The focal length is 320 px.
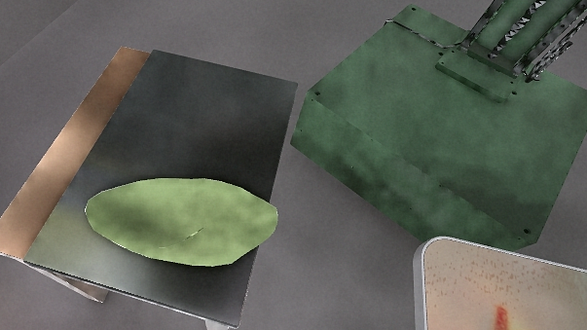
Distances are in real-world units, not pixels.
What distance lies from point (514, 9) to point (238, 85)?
637mm

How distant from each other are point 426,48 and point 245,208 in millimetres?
748

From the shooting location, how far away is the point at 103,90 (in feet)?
1.605

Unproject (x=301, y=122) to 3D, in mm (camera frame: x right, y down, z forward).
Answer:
(7, -104, 821)

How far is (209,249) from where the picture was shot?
1.171 ft

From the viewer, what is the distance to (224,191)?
399 millimetres

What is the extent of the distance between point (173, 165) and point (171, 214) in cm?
8.4

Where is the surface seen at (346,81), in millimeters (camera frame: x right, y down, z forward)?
(109, -193, 800)

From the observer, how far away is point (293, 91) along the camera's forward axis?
1.779 ft

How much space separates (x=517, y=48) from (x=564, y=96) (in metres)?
0.188

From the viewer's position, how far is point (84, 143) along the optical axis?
43.0 cm

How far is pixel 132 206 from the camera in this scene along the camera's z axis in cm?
36.0

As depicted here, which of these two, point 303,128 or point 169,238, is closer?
point 169,238

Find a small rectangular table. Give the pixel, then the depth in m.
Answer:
[170, 136], 0.445 m

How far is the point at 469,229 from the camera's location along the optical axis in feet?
2.357

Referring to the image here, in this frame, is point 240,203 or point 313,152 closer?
point 240,203

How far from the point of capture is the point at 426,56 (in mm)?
905

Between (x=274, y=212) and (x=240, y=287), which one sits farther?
(x=274, y=212)
